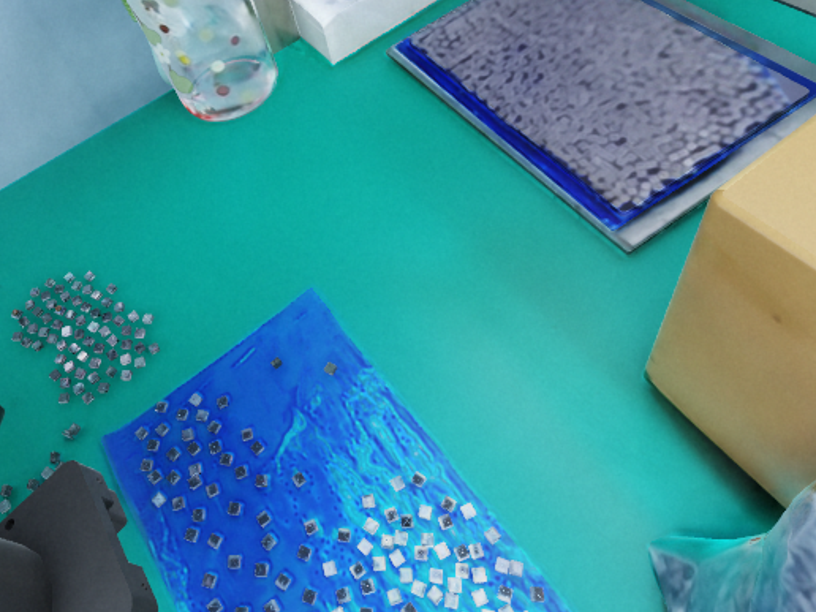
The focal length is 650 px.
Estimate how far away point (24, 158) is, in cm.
91.8
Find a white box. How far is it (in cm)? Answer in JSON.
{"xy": [339, 35], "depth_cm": 52.0}
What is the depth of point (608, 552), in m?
0.29
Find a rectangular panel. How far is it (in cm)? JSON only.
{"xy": [679, 109], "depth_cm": 41.0}
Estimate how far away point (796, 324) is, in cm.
21.3
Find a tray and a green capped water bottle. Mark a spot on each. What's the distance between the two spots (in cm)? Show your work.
Tray: at (679, 200), depth ~ 38.1 cm
Green capped water bottle: at (222, 35), depth ~ 46.6 cm
Gap in the image plane ~ 30.7 cm
Depth gap = 46.6 - 38.1 = 8.5 cm
Total distance = sqrt(gap in the image plane**2 + depth gap**2) = sqrt(30.7**2 + 8.5**2) = 31.9 cm
